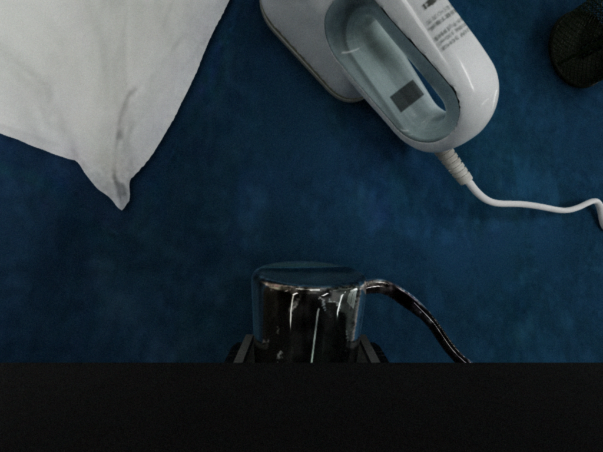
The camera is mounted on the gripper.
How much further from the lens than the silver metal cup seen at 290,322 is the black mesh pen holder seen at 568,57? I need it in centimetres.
12.3 centimetres
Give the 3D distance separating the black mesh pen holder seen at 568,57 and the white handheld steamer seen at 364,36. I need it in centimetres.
22.5 centimetres
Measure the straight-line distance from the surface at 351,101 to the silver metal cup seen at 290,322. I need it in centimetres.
19.0 centimetres
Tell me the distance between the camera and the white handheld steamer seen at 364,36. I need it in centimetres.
18.4 centimetres
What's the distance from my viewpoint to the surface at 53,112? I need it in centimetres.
18.0 centimetres
